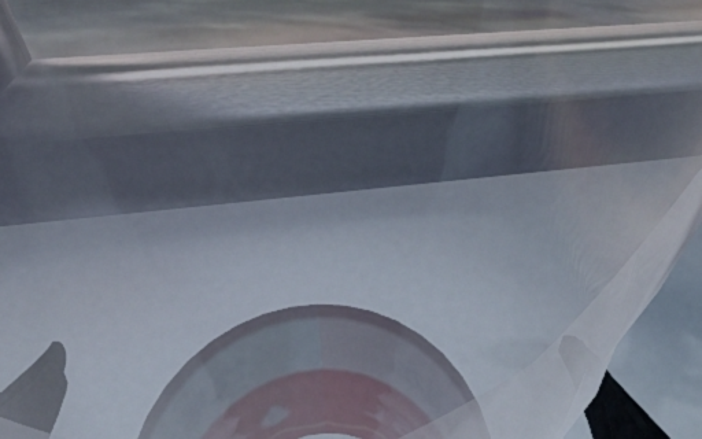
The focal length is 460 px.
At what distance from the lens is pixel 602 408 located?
0.07m

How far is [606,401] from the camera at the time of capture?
7.3 cm

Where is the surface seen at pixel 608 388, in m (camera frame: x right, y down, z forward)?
(0.040, 0.027, 0.072)

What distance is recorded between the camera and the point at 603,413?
0.07 meters

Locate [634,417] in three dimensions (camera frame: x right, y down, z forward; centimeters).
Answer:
(4.1, 2.8, 6.6)

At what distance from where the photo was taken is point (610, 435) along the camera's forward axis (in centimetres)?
7.2

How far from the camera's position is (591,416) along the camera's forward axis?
0.08m

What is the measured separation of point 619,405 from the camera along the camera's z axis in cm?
7.0

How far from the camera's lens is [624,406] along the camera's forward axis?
6.8 centimetres

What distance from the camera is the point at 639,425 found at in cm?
6.5

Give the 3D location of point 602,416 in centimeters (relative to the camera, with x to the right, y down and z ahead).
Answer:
(4.1, 3.2, 7.4)

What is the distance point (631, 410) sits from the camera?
0.07 m
